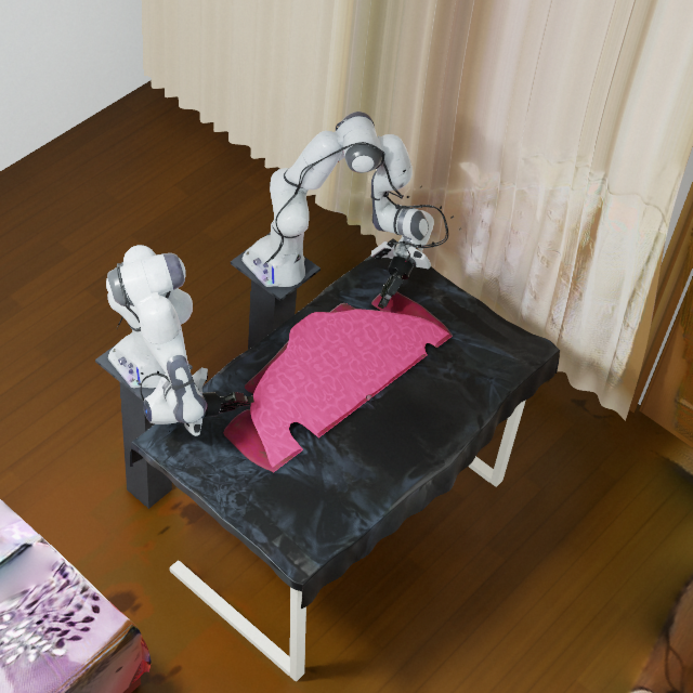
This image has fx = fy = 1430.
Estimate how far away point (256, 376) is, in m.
4.559
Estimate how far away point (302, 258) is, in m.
4.799
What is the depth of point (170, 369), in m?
4.003
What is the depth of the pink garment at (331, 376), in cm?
467.1
